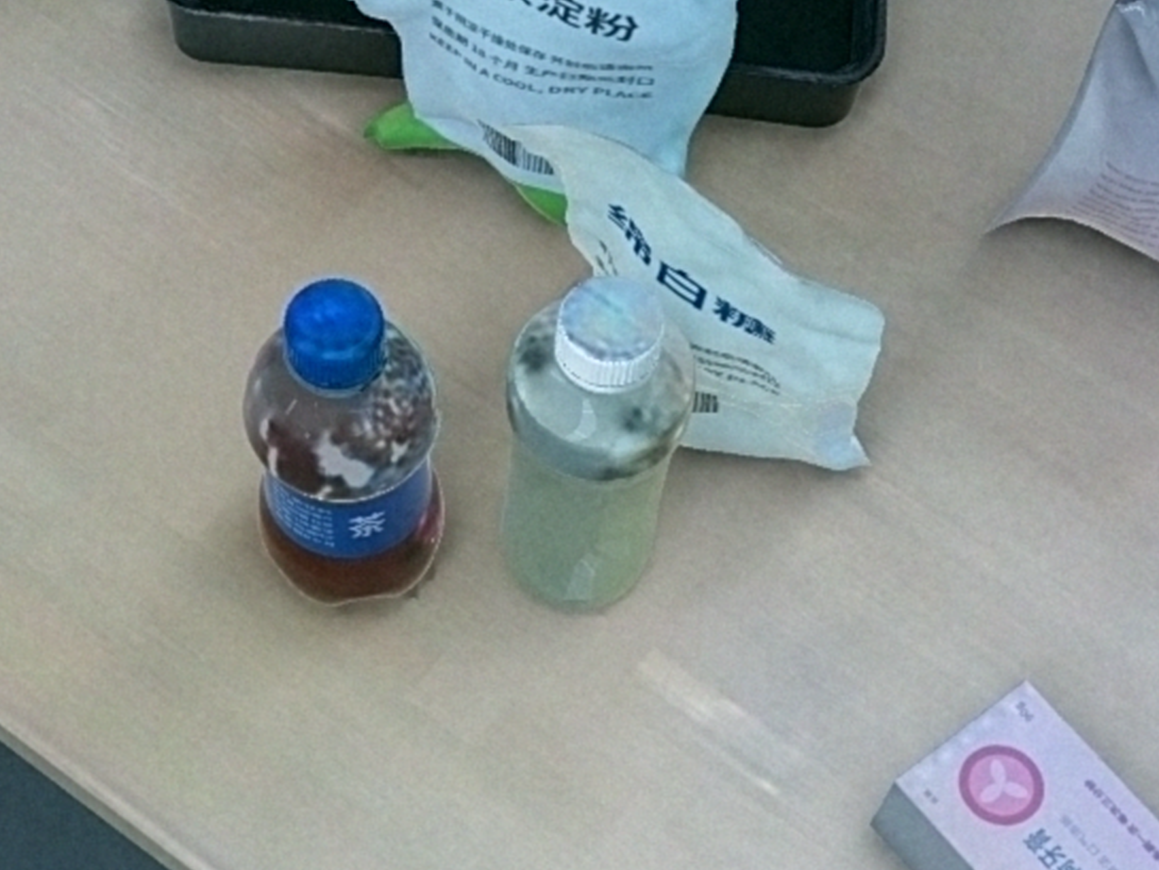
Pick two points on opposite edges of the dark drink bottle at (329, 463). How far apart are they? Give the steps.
Physical span ≈ 5.2 cm
Edges: (263, 469), (429, 456)
Apparent span = sqrt((429 - 263)^2 + (469 - 456)^2) = 167 px
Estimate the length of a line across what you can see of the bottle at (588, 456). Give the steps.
Physical span ≈ 5.1 cm
Edges: (510, 445), (667, 468)
Apparent span = sqrt((667 - 510)^2 + (468 - 445)^2) = 159 px
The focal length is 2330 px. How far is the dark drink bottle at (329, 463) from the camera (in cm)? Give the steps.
Depth = focal length * physical span / apparent span = 2330 * 5.2 / 167 = 72.6 cm
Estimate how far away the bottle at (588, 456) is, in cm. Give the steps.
Depth = focal length * physical span / apparent span = 2330 * 5.1 / 159 = 74.7 cm
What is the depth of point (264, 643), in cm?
81.7
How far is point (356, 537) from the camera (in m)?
0.764
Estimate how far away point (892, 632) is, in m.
0.824
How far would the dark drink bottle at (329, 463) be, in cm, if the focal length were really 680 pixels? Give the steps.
Depth = focal length * physical span / apparent span = 680 * 5.2 / 167 = 21.2 cm
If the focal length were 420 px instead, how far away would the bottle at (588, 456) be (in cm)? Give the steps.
Depth = focal length * physical span / apparent span = 420 * 5.1 / 159 = 13.5 cm
